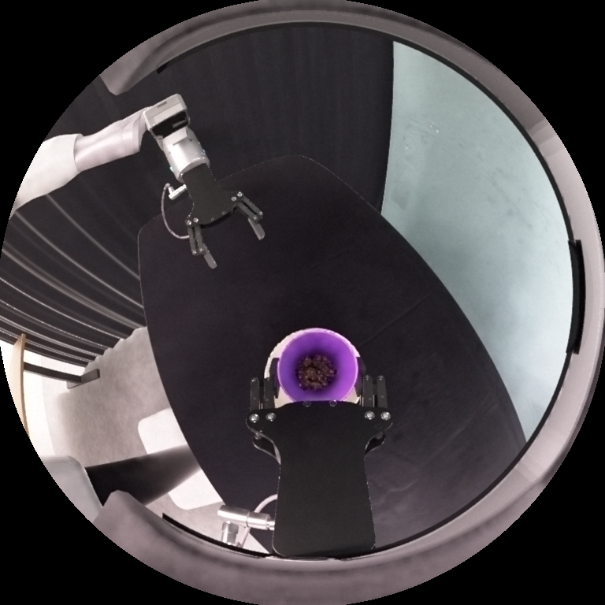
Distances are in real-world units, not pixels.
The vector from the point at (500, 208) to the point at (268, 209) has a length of 62.5 cm.
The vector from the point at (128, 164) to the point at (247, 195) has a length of 46.1 cm.
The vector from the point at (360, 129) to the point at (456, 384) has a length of 81.2 cm.
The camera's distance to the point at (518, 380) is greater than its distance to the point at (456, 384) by 13.7 cm.
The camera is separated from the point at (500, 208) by 34.2 cm.
